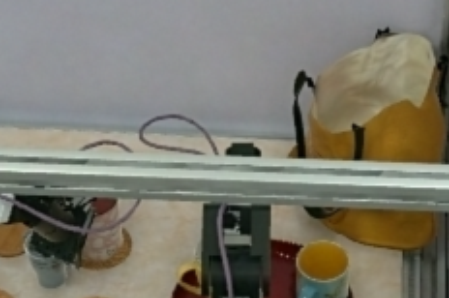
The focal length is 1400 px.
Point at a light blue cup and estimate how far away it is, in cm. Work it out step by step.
Pixel: (320, 266)
Endpoints: (296, 282), (348, 282)
Apparent size = 348 − 296 = 52 px
Actual size ≈ 8.3 cm
Distance from the camera = focal length × actual size ÷ apparent size = 1400 × 8.3 ÷ 52 = 223.5 cm
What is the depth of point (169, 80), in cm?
253.8
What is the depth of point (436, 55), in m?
2.450
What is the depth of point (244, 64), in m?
2.497
